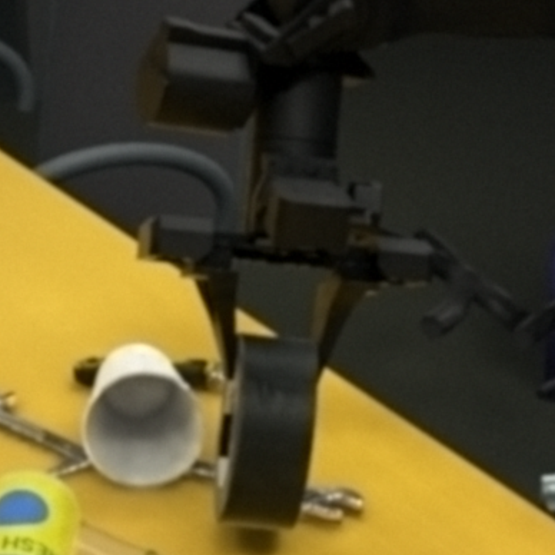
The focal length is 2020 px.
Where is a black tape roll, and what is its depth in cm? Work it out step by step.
Position in the image: (271, 419)
Endpoints: (255, 527), (277, 336)
Size in the image = √((277 - 255)² + (527 - 336)²) = 192 px
Real size ≈ 12.3 cm
Distance from the camera = focal length × real size / size in the image = 2020 × 12.3 / 192 = 129.4 cm
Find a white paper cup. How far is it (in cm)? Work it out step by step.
Position in the image: (145, 411)
Endpoints: (90, 399), (204, 439)
Size in the image = √((204 - 90)² + (439 - 399)²) = 121 px
Real size ≈ 8.5 cm
Distance from the camera = focal length × real size / size in the image = 2020 × 8.5 / 121 = 141.9 cm
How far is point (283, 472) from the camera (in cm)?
126.7
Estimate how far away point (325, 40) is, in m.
1.264
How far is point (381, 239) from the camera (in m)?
1.307
